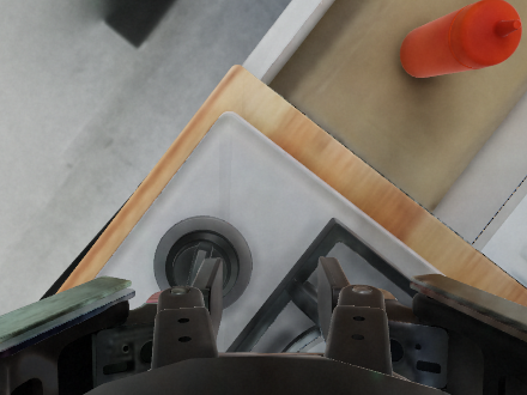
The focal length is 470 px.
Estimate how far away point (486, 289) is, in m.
0.25
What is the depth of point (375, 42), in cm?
32.0
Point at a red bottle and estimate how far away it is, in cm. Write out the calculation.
Location: (456, 42)
Edge pixels: (451, 12), (470, 70)
Span in pixels = √((470 − 451)² + (70 − 12)²) = 61 px
True span ≈ 3.3 cm
Depth = focal length × true span ÷ span in pixels = 470 × 3.3 ÷ 61 = 25.4 cm
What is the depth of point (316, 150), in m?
0.24
